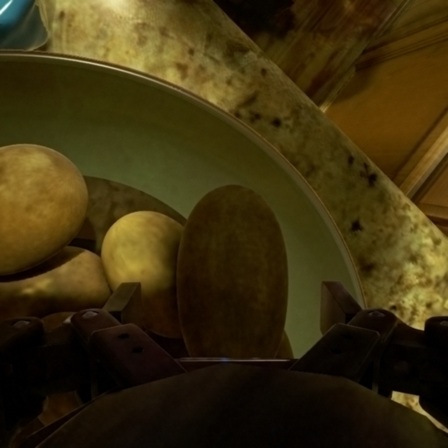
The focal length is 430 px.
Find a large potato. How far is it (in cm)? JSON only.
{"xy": [235, 292], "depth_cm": 17.1}
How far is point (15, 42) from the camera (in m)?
0.18
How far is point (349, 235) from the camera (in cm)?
30.9
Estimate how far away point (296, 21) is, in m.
1.20
